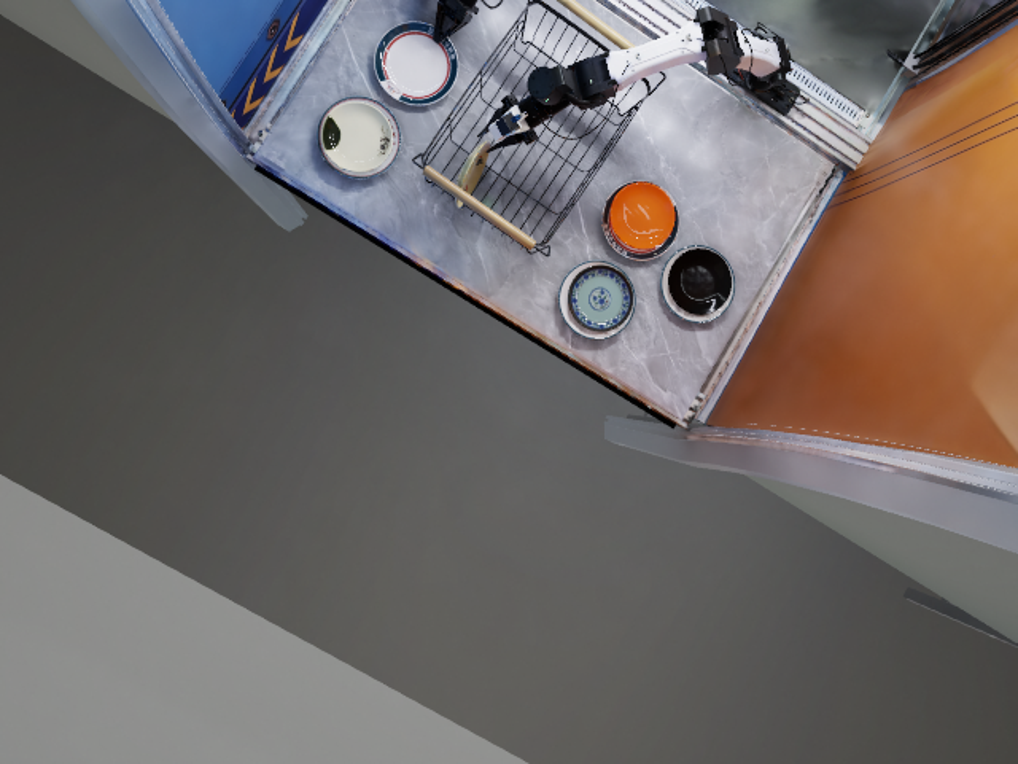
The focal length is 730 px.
Looking at the picture, what's the actual width of the pale green patterned plate at (589, 292)?
[A] 0.07 m
[B] 0.04 m
[C] 0.15 m
[D] 0.02 m
Answer: C
Looking at the picture, what's the actual width of the orange plate at (651, 218)?
[A] 0.31 m
[B] 0.15 m
Answer: B
Looking at the picture, what's the actual width of the black plate at (687, 280)?
[A] 0.15 m
[B] 0.08 m
Answer: A
